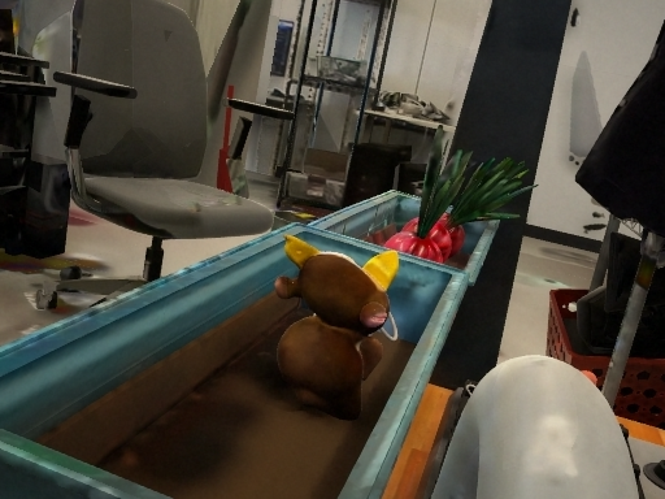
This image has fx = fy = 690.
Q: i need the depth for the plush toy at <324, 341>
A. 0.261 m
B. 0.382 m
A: A
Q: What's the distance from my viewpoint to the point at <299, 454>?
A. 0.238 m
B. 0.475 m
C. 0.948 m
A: A
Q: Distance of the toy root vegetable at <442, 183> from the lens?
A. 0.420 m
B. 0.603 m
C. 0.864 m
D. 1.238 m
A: A
